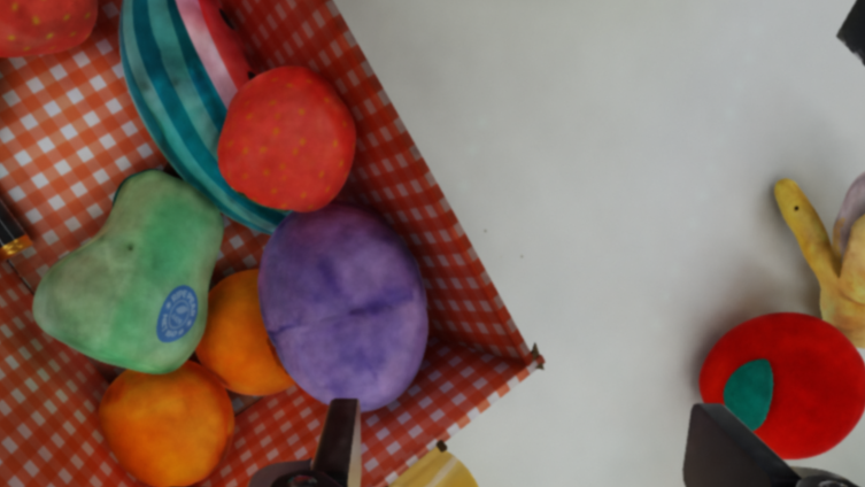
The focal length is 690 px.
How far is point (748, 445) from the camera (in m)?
0.139
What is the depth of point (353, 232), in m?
0.258
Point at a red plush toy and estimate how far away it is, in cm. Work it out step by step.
Position in the image: (296, 118)
Edges: (268, 207), (310, 69)
Span in the image = √((310 - 268)² + (207 - 69)²) = 144 px
Actual span ≈ 5.0 cm
Depth = focal length × actual span / span in the image = 690 × 5.0 / 144 = 24.0 cm
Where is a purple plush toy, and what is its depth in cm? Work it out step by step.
Position in the image: (311, 286)
Edges: (266, 329), (423, 284)
Span in the image = √((423 - 266)² + (329 - 284)²) = 163 px
Actual span ≈ 6.3 cm
Depth = focal length × actual span / span in the image = 690 × 6.3 / 163 = 26.7 cm
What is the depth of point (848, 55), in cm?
41.1
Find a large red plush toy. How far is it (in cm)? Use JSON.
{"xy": [781, 369], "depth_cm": 35.5}
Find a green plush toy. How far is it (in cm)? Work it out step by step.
Position in the image: (156, 254)
Edges: (83, 354), (212, 202)
Span in the image = √((212 - 83)² + (354 - 202)²) = 199 px
Actual span ≈ 7.7 cm
Depth = focal length × actual span / span in the image = 690 × 7.7 / 199 = 26.7 cm
